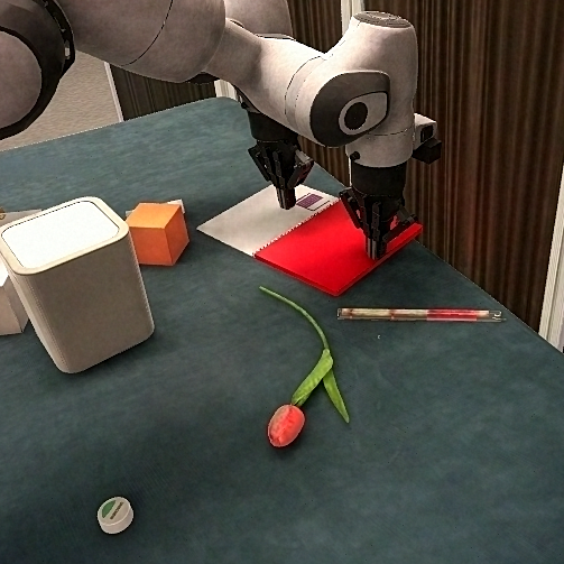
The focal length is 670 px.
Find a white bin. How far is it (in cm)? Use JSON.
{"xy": [59, 271], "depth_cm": 75.2}
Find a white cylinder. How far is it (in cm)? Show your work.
Location: (111, 515)
Edge pixels: (108, 499), (121, 531)
Span in the image = √((121 − 108)² + (531 − 499)²) = 35 px
Real span ≈ 3.4 cm
Depth = focal length × real span / span in the image = 670 × 3.4 / 35 = 65.1 cm
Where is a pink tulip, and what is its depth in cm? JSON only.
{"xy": [284, 432], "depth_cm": 69.7}
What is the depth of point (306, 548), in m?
0.62
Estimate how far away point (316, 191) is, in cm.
117.5
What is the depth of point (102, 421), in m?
0.76
